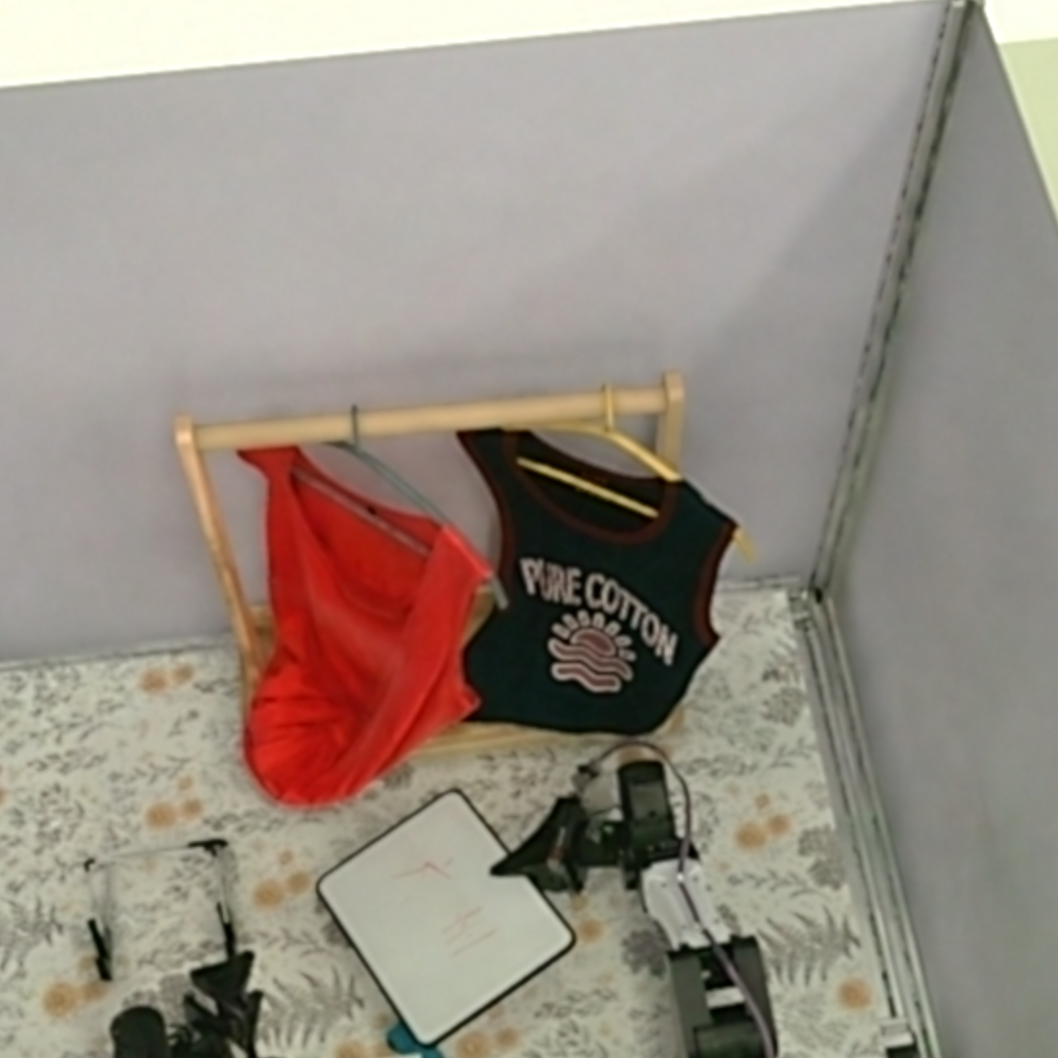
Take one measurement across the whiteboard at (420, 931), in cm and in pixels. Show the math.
Physical size ≈ 18.4 cm
Edges: (366, 969), (499, 877)
Apparent size = sqrt((499 - 366)^2 + (969 - 877)^2) = 162 px
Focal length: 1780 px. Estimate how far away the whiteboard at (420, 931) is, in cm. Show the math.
Distance = focal length * physical size / apparent size = 1780 * 18.4 / 162 = 202.2 cm
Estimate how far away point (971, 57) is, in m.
1.658
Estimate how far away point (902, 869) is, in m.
2.275
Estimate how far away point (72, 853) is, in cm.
227.1
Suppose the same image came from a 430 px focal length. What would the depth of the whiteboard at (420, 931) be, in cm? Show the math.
Distance = focal length * physical size / apparent size = 430 * 18.4 / 162 = 48.8 cm
